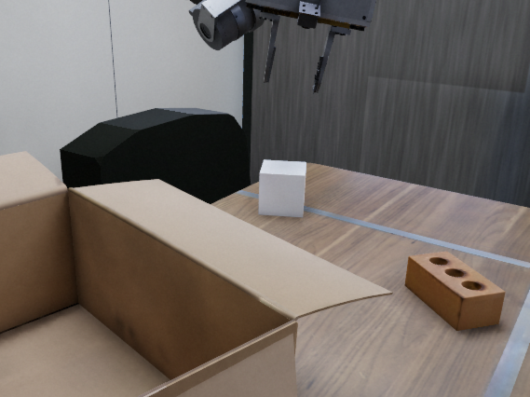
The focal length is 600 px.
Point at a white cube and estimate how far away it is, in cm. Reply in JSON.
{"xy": [274, 179], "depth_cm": 85.4}
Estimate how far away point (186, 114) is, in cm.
204.0
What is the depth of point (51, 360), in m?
0.53
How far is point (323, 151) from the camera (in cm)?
231.0
